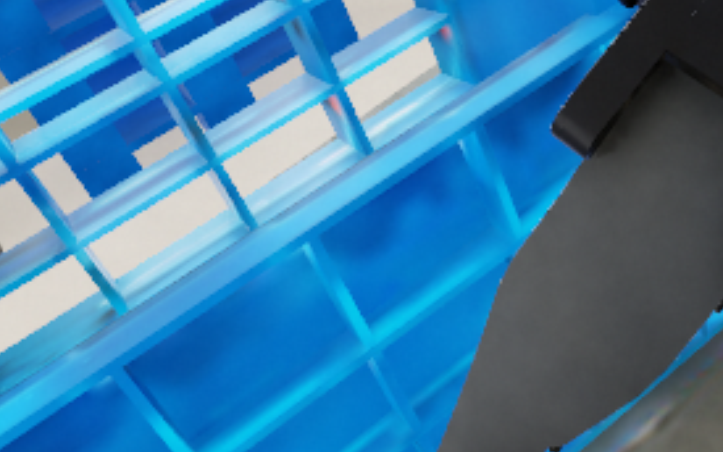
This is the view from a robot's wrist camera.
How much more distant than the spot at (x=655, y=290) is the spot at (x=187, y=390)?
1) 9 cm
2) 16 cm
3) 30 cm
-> 2)
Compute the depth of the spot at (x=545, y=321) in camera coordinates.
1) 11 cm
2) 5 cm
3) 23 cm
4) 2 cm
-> 1)
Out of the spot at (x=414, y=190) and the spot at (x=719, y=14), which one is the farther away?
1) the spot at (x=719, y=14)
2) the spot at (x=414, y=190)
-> 2)
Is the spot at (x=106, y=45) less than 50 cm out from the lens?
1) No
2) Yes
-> 2)
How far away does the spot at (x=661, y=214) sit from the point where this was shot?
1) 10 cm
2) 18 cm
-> 1)
